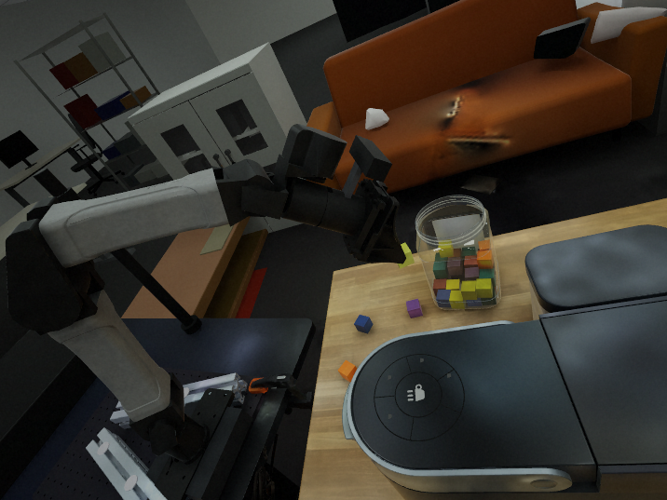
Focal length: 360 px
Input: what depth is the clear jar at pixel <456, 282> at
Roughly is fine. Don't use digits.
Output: Sixty-five centimetres.
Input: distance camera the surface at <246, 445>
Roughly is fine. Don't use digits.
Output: Sixty-six centimetres.
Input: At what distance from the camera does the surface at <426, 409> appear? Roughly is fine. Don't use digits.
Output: Twenty-eight centimetres.
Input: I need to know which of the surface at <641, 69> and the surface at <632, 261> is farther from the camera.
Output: The surface at <641, 69>.
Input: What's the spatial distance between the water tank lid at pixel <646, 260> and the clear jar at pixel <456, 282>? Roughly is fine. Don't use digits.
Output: Thirty-six centimetres.
